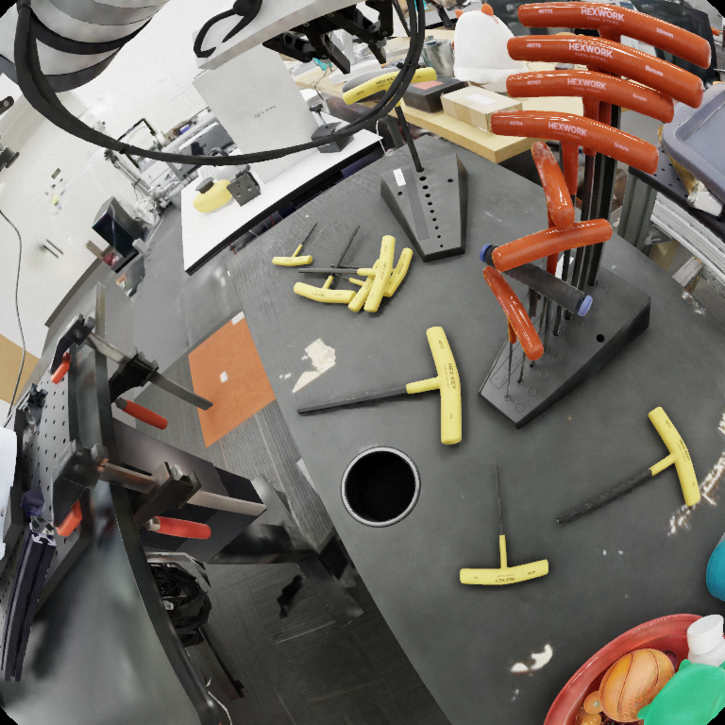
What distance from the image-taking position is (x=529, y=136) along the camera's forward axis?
0.508ft

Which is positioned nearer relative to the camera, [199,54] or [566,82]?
[566,82]

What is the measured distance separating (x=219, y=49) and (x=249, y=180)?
803 mm

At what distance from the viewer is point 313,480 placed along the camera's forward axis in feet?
1.17

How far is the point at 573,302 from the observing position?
0.17 m

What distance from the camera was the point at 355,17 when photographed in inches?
8.34

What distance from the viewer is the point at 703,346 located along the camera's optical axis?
249 mm

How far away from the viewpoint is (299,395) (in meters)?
0.42

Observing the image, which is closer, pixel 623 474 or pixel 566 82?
pixel 566 82

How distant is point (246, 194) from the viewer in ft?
2.94

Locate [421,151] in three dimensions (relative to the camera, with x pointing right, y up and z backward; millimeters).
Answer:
(116, 414, -582)

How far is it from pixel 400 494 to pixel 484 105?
2.153 feet

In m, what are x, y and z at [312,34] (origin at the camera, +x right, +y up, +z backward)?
(-0.047, 0.311, -0.219)

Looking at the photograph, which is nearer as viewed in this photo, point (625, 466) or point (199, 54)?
point (199, 54)

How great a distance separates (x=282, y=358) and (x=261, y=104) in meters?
0.79

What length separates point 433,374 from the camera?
14.35 inches

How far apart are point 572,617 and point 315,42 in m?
0.58
